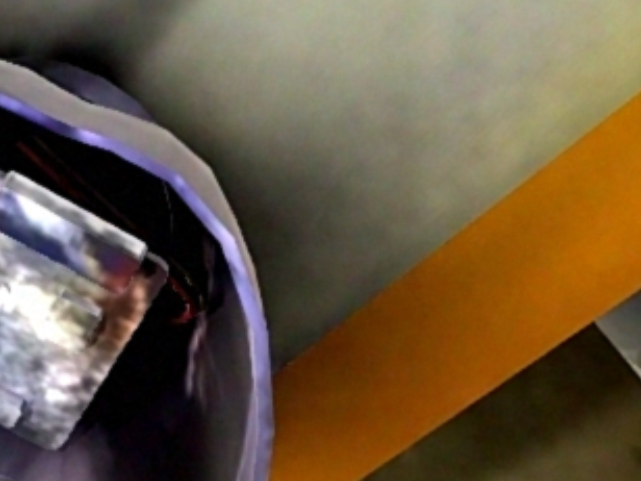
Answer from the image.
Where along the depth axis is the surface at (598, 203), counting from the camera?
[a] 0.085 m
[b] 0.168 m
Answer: b
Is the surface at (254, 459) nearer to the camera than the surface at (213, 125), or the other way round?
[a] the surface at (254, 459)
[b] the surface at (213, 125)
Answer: a
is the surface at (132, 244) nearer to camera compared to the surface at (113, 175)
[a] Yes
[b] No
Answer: a
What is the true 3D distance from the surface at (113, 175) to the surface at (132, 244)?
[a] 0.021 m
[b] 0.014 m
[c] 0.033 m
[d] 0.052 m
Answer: c
